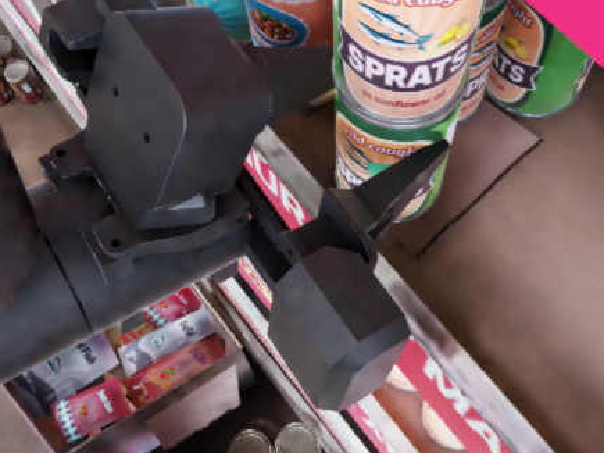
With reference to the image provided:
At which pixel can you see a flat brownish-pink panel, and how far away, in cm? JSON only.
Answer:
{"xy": [495, 138], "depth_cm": 39.0}

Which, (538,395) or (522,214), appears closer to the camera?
(538,395)

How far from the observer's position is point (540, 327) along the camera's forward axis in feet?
1.145

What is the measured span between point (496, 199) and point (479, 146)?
0.098 feet

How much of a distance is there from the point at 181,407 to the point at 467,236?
0.757 metres

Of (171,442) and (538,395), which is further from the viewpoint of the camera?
(171,442)

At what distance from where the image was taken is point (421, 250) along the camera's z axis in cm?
36.5

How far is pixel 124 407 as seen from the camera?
1089 millimetres

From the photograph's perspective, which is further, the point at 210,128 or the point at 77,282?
the point at 77,282

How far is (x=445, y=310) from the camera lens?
355 millimetres

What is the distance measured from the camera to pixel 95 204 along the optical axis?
254 millimetres

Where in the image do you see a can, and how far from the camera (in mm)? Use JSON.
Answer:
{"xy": [253, 452], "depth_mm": 1137}

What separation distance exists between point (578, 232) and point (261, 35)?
178mm

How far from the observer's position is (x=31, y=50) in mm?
1463

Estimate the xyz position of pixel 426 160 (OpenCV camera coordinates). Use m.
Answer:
(0.049, -0.026, 0.301)

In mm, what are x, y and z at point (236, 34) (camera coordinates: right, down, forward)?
(-35, -104, 416)

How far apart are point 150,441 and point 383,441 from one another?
2.294ft

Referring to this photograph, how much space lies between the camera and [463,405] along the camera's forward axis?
319 mm

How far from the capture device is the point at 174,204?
24.0 cm
